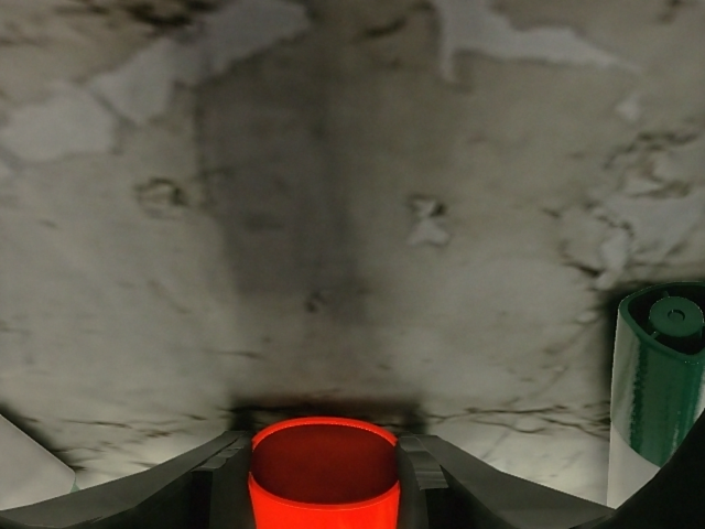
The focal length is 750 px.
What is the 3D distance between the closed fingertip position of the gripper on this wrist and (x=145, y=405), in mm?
29

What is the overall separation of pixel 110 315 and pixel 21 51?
4.2cm

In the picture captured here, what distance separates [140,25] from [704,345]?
0.075 m

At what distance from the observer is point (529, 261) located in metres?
0.094

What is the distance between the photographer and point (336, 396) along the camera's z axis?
0.119 meters

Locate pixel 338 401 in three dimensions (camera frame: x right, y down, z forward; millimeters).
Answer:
(-2, 22, 120)

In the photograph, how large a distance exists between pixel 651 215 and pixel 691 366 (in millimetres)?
19

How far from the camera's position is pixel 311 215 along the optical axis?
87 mm

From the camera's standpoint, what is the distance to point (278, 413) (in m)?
0.123

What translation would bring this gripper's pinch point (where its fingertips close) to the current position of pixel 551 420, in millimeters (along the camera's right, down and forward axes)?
(37, 1, 5)

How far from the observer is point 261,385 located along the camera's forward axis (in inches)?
4.57

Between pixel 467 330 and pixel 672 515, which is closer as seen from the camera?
pixel 672 515

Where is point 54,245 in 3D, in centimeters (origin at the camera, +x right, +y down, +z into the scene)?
(-3.6, -0.2, 9.1)

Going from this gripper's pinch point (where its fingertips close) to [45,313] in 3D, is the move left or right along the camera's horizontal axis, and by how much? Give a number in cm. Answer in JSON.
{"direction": "left", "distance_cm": 3.7}

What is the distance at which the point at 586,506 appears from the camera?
0.067 m

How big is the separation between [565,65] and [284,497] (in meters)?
0.074

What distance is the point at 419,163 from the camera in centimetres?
8.1

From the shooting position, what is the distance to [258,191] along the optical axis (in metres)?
0.084

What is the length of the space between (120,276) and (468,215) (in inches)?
1.73

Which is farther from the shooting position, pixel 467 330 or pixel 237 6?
pixel 467 330

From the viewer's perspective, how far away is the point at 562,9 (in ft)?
0.219

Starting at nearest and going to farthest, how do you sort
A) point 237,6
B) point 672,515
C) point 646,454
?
1. point 672,515
2. point 237,6
3. point 646,454

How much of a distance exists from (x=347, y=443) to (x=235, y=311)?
3.1cm

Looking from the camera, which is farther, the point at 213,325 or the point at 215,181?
the point at 213,325

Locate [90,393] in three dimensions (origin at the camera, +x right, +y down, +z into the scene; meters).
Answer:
(-0.041, 0.020, 0.118)

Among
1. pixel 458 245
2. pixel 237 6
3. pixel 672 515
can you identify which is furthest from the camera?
pixel 458 245
